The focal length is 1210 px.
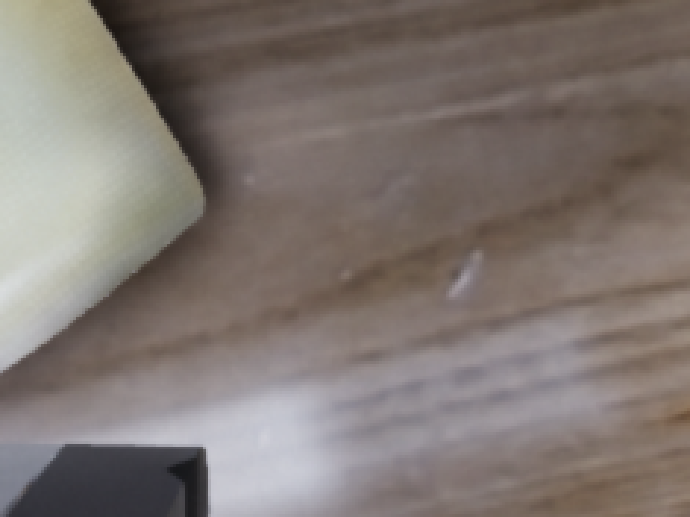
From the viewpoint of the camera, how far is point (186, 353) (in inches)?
7.83

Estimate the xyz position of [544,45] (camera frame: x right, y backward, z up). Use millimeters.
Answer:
(33, -200, 36)

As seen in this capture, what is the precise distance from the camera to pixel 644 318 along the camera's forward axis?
20.6 cm

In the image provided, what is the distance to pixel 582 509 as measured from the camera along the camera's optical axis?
0.21 m

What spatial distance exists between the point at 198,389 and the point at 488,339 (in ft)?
0.16

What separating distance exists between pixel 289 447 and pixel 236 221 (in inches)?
1.51

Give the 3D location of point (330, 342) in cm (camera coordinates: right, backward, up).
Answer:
(-0.2, -20.1, -1.4)

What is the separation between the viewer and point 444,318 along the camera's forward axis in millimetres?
202

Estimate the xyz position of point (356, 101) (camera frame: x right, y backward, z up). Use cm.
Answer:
(0.2, -19.8, 2.6)

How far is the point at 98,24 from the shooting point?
18.4 cm

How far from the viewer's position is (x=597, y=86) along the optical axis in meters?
0.20

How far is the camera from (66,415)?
198mm

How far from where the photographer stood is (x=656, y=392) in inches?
8.15

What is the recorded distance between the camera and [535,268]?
20.3 cm
